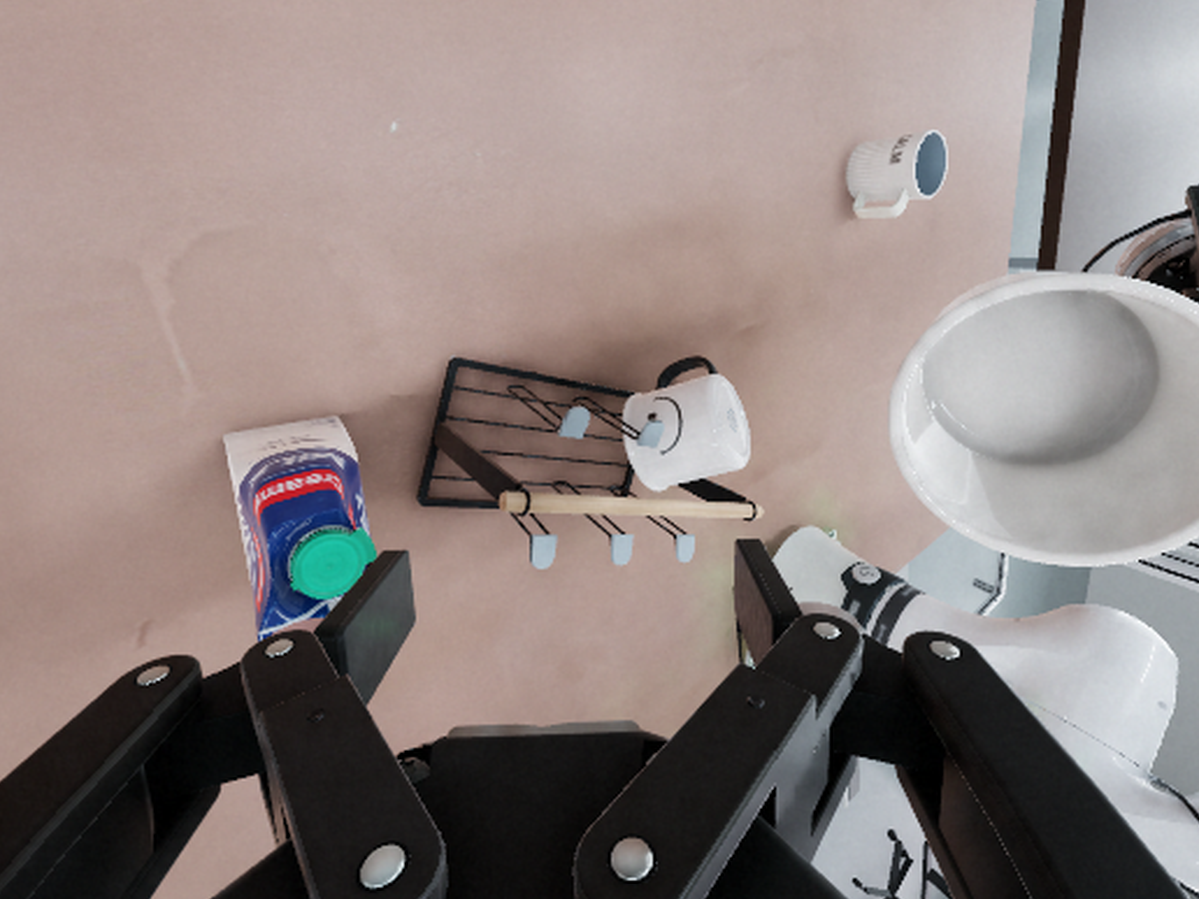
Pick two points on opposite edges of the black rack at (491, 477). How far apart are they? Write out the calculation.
Real size ≈ 29.5 cm
Edge pixels: (427, 448), (762, 515)
Size in the image = √((762 − 427)² + (515 − 448)²) = 342 px
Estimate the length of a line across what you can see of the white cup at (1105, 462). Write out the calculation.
Real size ≈ 8.9 cm
Edge pixels: (1072, 566), (1163, 288)
Size in the image = √((1163 − 1072)² + (566 − 288)²) = 293 px
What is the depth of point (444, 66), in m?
0.436
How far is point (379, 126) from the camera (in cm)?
41.8
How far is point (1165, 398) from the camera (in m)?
0.210
